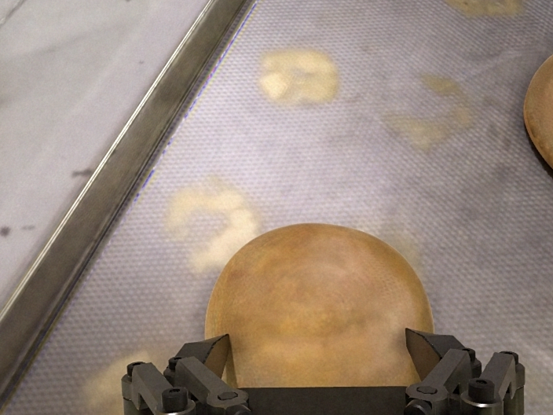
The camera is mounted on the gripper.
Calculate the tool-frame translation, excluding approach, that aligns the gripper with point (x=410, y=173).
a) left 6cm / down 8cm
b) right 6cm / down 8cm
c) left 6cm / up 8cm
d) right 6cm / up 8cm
d) right 6cm / up 8cm

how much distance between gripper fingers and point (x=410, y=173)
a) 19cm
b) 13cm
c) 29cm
b) 13cm

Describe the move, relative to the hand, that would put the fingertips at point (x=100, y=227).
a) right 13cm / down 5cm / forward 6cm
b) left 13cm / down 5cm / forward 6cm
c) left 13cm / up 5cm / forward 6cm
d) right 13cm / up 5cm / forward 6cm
c) left 13cm / up 5cm / forward 6cm

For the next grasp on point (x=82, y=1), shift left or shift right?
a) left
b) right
a) left

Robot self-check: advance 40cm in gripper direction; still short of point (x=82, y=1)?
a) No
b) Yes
a) No

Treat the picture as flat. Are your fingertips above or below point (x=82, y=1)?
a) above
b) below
b) below

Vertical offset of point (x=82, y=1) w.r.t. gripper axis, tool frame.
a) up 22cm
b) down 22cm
a) up 22cm

